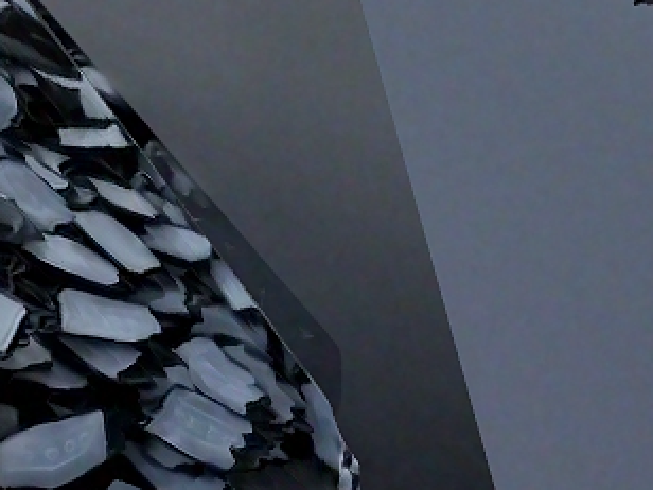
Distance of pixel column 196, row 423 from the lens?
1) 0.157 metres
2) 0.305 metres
2
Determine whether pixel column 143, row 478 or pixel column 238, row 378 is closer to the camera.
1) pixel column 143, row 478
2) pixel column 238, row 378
1
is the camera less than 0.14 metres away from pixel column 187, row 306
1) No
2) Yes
1
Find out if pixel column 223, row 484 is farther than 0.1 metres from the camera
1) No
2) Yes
2
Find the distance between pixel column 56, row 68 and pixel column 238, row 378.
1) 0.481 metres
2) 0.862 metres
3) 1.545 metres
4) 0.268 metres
4
